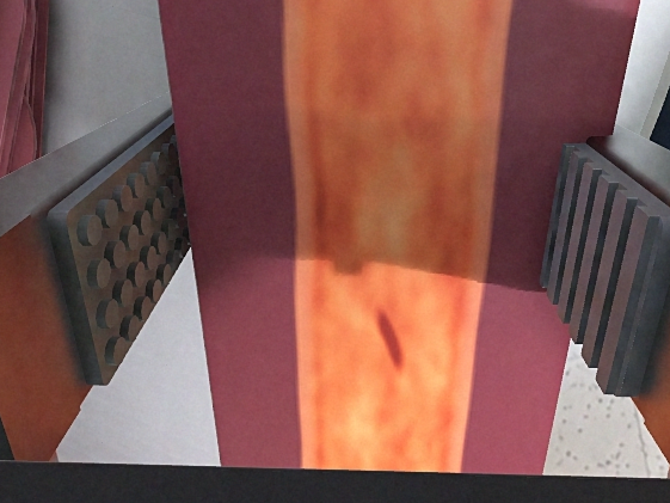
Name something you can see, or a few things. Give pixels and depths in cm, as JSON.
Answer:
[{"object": "flat maroon sleeves", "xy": [0, 136], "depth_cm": 13.8}]

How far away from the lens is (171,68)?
0.064m

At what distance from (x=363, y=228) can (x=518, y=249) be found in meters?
0.023

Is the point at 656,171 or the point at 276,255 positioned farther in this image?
the point at 276,255

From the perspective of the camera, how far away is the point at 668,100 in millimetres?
388

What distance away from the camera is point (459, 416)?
9.2 centimetres

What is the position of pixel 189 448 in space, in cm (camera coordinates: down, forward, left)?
(8.2, 23.5, 6.2)

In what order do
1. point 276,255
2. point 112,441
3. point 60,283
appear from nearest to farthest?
point 60,283 → point 276,255 → point 112,441

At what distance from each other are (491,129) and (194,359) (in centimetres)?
16.9

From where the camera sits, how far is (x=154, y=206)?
0.228ft

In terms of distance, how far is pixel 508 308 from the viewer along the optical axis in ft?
0.265

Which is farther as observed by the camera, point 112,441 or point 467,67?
point 112,441

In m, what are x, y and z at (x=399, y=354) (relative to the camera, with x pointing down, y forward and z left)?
(0.016, 0.085, -0.010)

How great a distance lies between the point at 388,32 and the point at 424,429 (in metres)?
0.066

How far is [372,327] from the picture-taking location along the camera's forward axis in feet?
0.272

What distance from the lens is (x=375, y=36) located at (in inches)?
2.39

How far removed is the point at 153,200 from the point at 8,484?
0.049m

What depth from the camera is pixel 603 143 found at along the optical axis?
0.064 m
